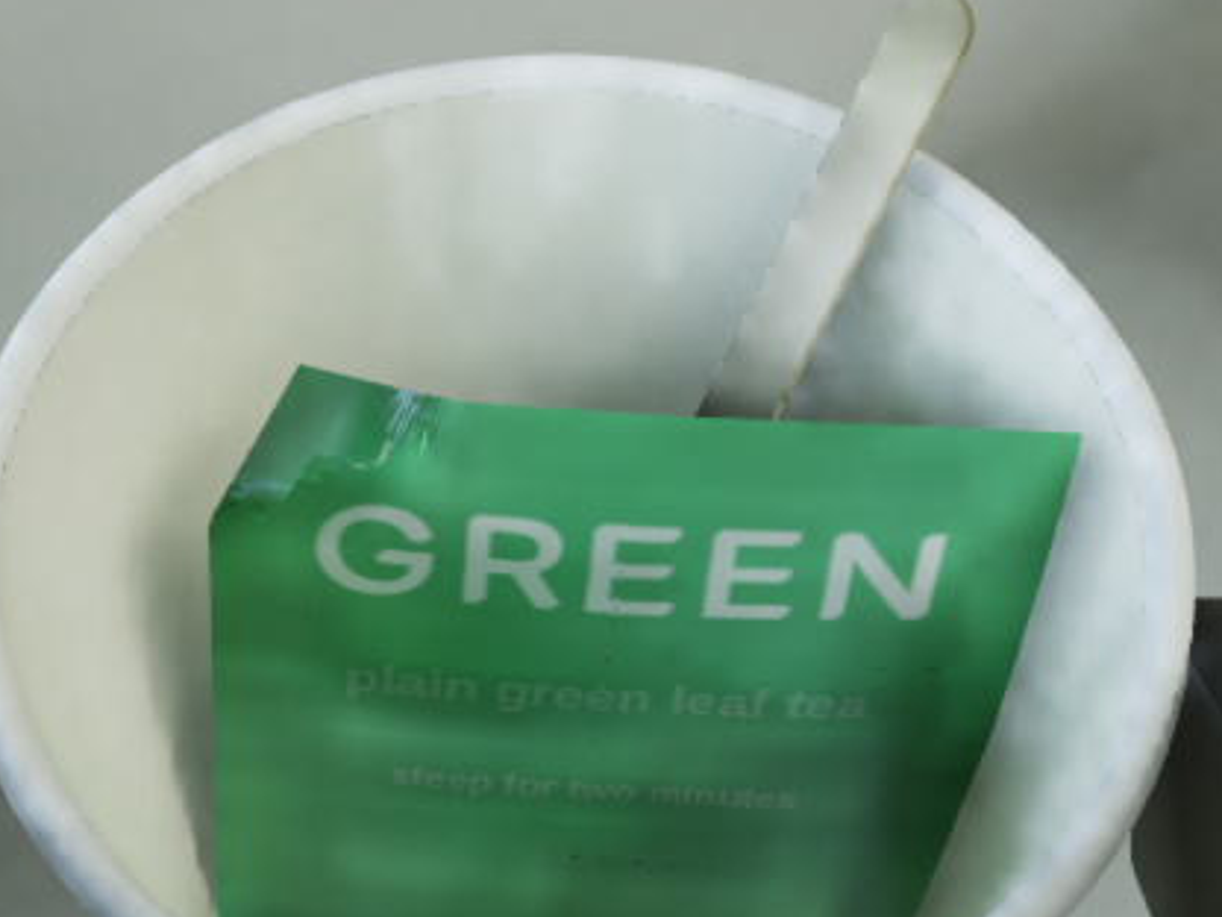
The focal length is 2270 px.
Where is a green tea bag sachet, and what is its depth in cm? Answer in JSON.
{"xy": [718, 771], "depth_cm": 18.5}
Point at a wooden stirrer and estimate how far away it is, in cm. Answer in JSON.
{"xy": [838, 248], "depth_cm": 17.7}
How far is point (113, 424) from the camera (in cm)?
17.6
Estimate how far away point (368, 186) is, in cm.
18.8
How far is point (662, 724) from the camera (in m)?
0.181
